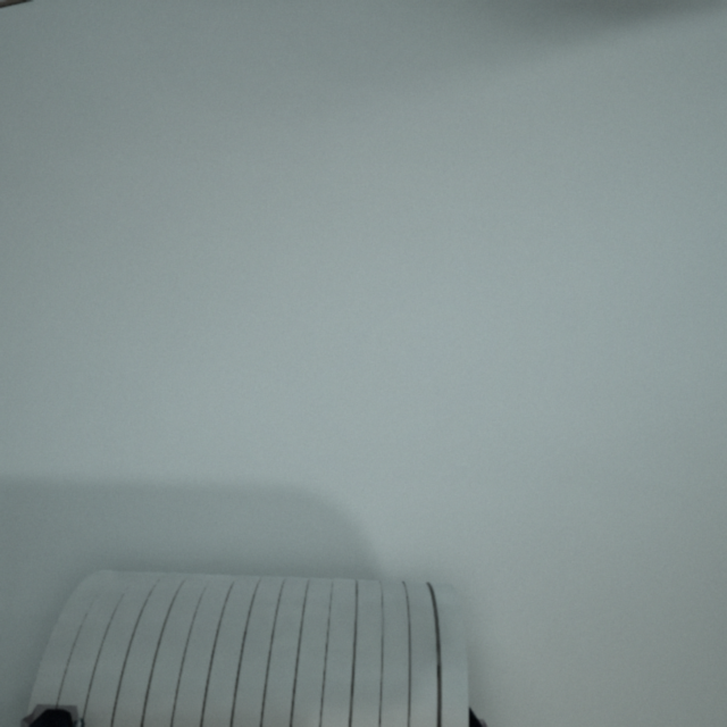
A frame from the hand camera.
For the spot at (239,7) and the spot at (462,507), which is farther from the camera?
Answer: the spot at (239,7)
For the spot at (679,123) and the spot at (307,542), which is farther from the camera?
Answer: the spot at (679,123)
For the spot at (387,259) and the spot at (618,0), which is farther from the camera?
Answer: the spot at (618,0)
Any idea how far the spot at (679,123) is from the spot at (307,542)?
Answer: 12.5 centimeters
